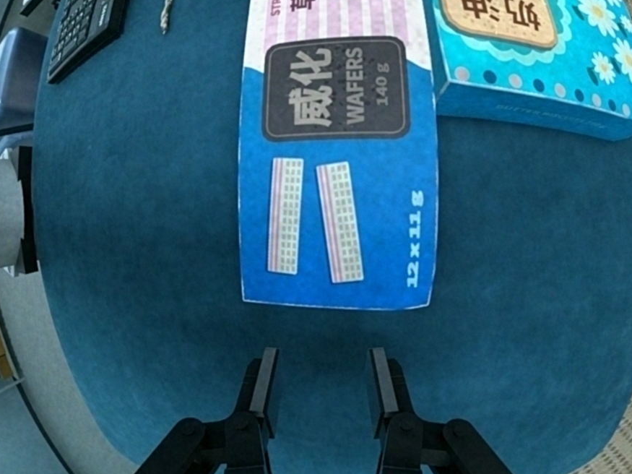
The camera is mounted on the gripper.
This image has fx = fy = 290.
Please report how much more distance separates the camera from point (328, 343) than from point (447, 140). I need it in inches.
1.3

How far into the scene is the black keyboard located at (82, 11), counting from the camera (inches)?
7.0

How far does the camera sit from point (537, 88) (inches)?
3.9

Camera distance of point (570, 139) (inches)?
5.5

How far does point (461, 407) lie from the point of view of this shot (inches)?
7.0

